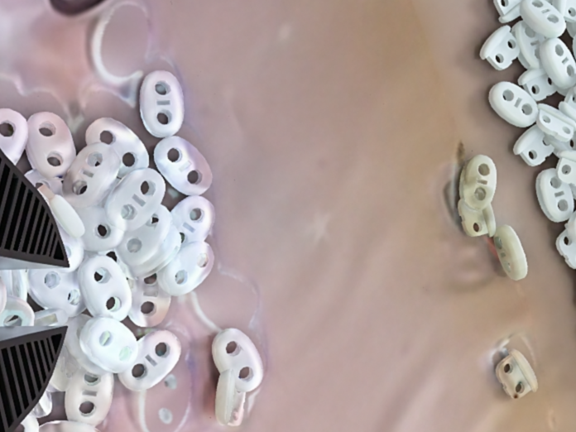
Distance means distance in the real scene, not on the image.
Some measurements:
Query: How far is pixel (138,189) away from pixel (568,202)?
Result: About 183 mm
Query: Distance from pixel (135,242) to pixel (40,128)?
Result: About 49 mm
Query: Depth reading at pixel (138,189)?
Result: About 253 mm
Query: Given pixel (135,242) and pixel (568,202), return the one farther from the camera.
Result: Pixel (568,202)
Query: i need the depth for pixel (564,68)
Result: About 324 mm
